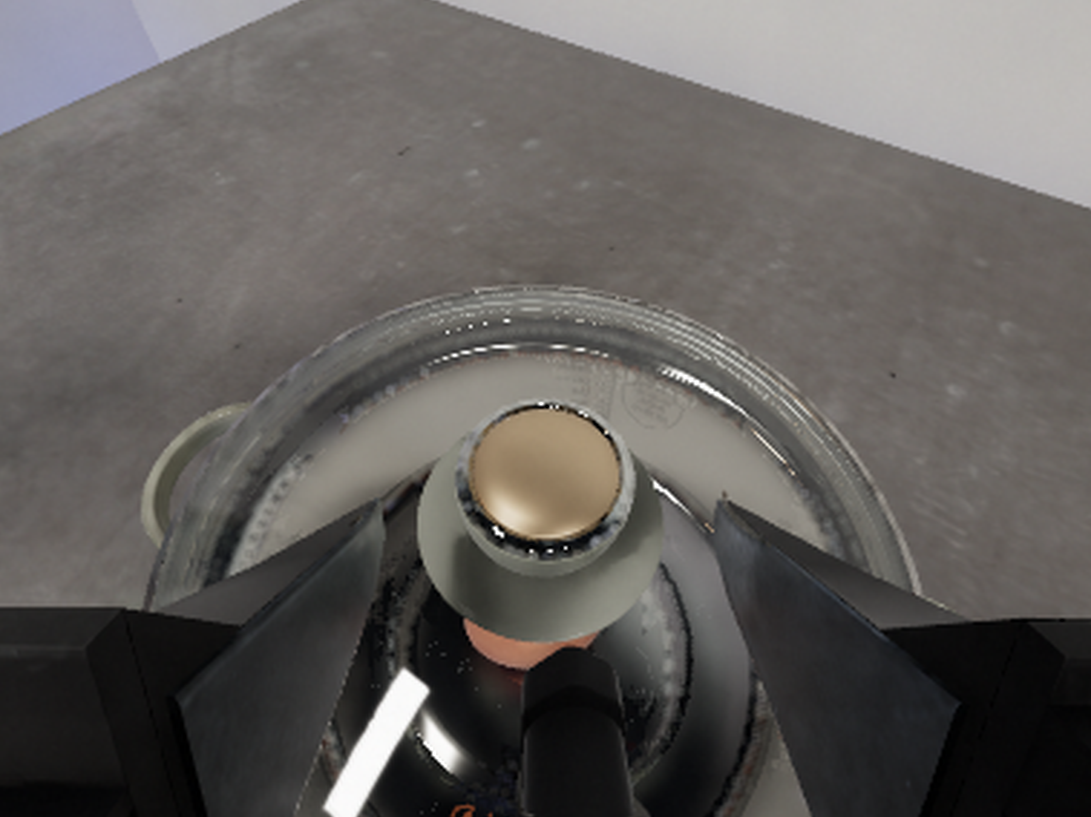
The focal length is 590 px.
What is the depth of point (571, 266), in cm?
46.9
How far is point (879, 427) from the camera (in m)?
0.38
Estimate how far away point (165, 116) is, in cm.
59.6
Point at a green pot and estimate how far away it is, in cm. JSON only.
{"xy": [154, 527], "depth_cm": 21.1}
